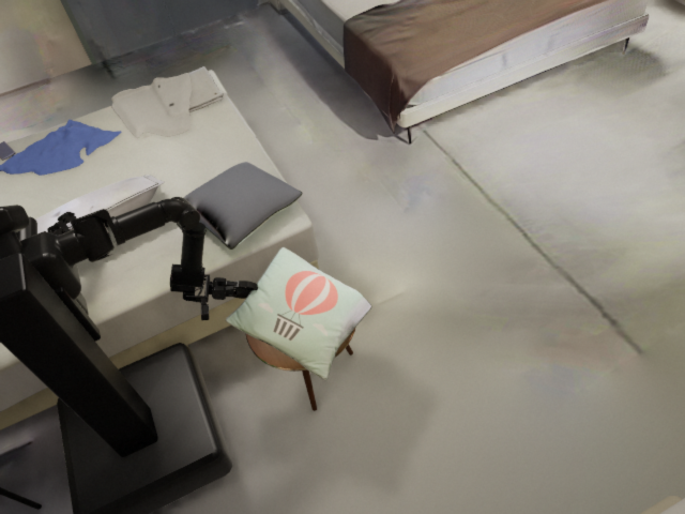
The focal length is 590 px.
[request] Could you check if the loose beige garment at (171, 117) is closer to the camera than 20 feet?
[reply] Yes.
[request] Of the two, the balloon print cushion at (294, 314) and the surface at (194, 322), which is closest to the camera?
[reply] balloon print cushion at (294, 314)
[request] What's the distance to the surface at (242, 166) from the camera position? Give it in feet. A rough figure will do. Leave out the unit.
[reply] 9
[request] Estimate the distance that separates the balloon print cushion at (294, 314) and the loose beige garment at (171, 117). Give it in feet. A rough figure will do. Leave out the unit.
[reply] 5
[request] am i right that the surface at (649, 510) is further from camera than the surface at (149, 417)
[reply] No.
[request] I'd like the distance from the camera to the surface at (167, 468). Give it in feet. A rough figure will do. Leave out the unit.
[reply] 7
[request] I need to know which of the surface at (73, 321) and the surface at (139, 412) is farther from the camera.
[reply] surface at (139, 412)
